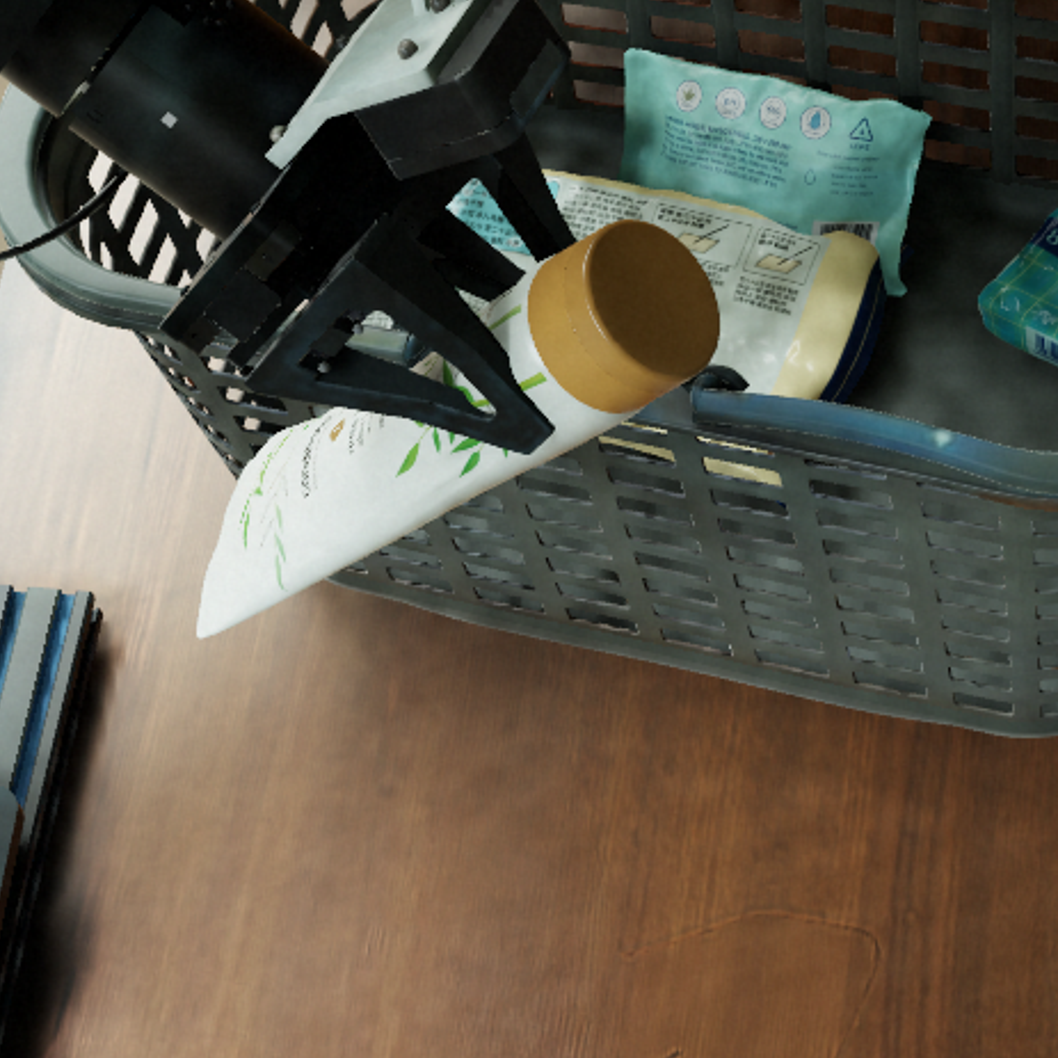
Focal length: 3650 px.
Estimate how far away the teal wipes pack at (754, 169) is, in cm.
149.5
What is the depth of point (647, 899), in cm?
135.0
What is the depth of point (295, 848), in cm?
139.7
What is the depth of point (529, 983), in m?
1.34
